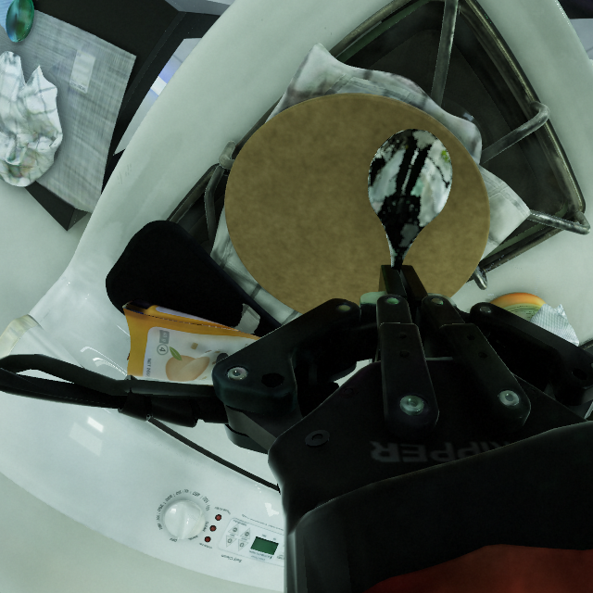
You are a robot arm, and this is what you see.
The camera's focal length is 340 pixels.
| forward gap from the fingertips along the tool axis to the stove grate at (447,24) | 0.033 metres |
| the stove grate at (447,24) L-R distance from jaws | right by 0.032 metres |
